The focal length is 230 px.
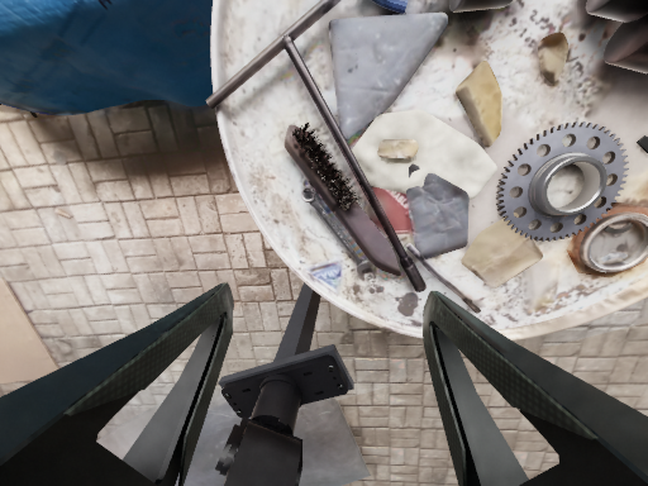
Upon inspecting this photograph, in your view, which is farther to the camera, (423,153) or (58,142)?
(58,142)

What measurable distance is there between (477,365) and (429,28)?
273 millimetres

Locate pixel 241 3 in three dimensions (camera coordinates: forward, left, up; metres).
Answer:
(0.220, 0.079, 0.229)

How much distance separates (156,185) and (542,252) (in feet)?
4.774

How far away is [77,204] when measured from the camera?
1.233 meters

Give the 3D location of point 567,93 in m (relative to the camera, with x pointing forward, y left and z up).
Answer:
(0.217, -0.230, 0.141)

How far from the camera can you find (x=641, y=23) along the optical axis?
0.583ft

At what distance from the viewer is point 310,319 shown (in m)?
0.517

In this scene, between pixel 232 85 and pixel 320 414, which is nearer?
pixel 232 85

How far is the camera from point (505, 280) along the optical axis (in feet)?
0.903

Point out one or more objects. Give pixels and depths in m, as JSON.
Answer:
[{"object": "toothed metal gear", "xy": [539, 171], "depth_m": 0.232}, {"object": "grey sandpaper", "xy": [439, 199], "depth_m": 0.252}, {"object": "wire brush", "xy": [294, 144], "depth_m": 0.242}, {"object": "tan scrap", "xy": [506, 252], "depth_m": 0.264}, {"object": "white rag", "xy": [428, 130], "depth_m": 0.233}, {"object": "combination wrench", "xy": [355, 258], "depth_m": 0.285}]

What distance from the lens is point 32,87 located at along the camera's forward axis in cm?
70.9

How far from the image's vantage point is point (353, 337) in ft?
4.580

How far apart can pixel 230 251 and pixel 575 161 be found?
128.8 cm

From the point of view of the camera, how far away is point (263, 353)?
58.60 inches

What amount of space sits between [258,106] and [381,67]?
129 millimetres

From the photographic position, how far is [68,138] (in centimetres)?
112.1

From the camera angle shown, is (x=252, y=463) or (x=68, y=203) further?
(x=68, y=203)
